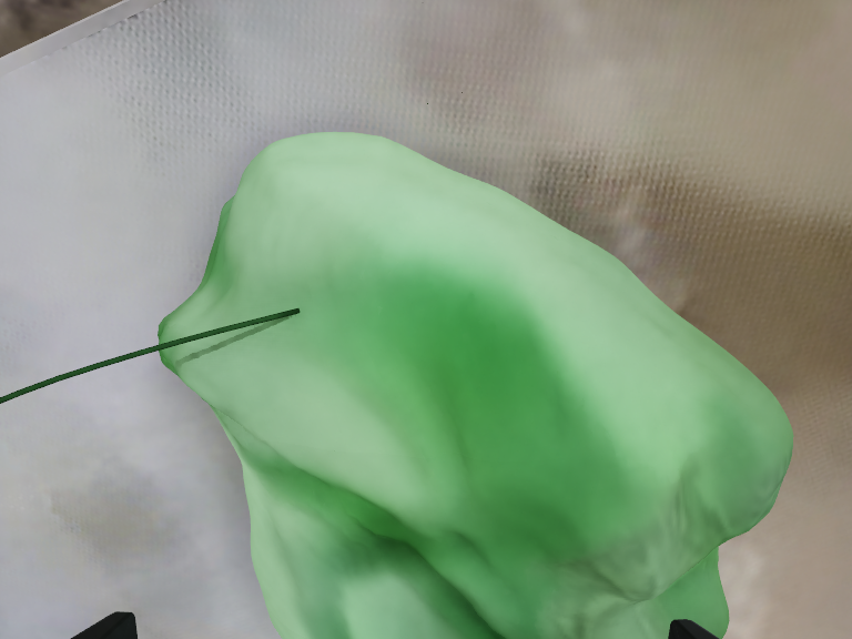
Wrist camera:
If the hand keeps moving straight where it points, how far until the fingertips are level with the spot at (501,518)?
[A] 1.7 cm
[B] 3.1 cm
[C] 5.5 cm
A

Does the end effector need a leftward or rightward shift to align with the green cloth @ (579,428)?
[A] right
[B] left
A

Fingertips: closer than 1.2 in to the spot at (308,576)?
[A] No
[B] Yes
A

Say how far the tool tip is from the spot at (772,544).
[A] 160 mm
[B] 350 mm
A

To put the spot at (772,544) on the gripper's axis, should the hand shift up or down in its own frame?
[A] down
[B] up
A

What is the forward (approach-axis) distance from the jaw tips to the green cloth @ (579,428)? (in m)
0.014 m

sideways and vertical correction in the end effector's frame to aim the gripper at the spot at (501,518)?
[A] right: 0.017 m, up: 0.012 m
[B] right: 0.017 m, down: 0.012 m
A

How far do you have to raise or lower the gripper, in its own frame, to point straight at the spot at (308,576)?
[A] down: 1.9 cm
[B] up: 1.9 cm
A

